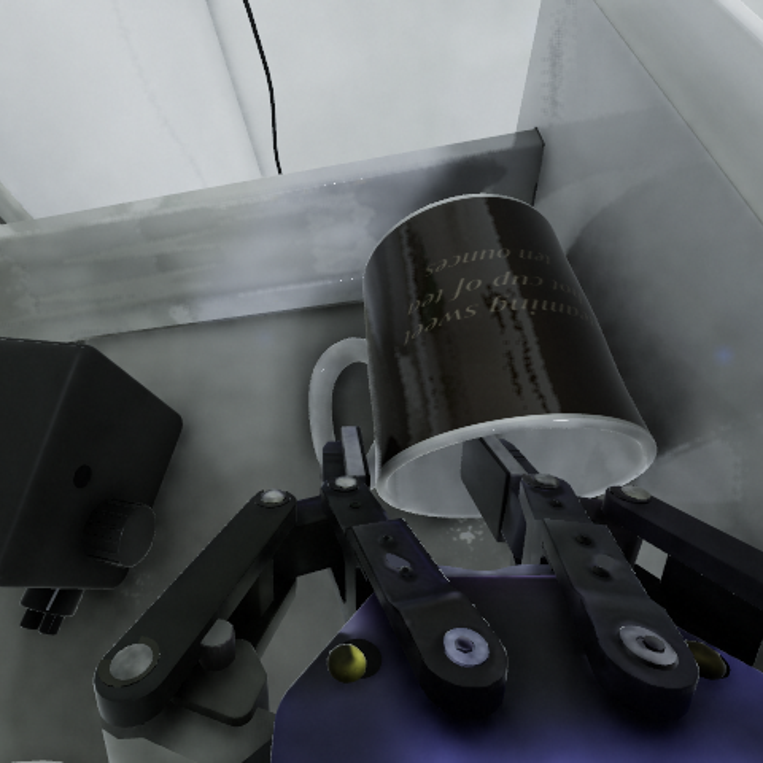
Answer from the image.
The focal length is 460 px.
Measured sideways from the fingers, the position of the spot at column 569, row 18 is 0.06 m right.
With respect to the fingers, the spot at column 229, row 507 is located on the left.
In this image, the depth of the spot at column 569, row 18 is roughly 0.17 m.
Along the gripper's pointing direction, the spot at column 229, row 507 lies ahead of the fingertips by 0.04 m.
